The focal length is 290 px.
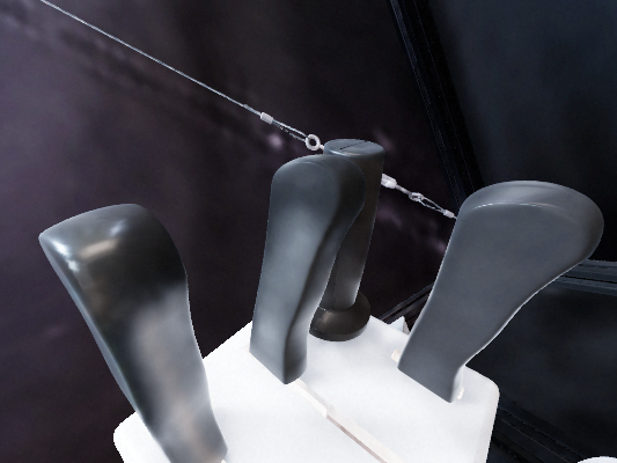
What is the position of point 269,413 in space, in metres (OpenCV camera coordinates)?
(-0.009, 0.042, 0.066)

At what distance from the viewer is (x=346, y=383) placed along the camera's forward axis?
73mm

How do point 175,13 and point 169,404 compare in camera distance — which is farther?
point 175,13

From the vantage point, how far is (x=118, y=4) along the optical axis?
215 mm

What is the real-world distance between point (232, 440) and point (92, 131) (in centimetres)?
23.8

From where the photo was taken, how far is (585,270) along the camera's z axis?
239 mm

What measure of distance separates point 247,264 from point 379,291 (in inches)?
5.46

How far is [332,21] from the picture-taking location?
10.96 inches

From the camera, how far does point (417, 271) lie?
31.7 centimetres

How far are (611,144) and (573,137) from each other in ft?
0.075

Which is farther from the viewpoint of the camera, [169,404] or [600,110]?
[600,110]

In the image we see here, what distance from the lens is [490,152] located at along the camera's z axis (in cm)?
29.5

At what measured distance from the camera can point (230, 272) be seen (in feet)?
0.808

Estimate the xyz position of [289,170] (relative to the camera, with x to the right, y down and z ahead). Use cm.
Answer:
(-0.4, -1.1, 5.4)

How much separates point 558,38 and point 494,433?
0.871 ft

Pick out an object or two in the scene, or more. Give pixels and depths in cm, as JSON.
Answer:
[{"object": "kitchen knife", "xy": [311, 218], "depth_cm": 5.4}]

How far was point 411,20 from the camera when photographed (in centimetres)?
27.7

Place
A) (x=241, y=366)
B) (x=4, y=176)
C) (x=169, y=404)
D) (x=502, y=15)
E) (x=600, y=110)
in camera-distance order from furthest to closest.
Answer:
(x=502, y=15) → (x=600, y=110) → (x=4, y=176) → (x=241, y=366) → (x=169, y=404)
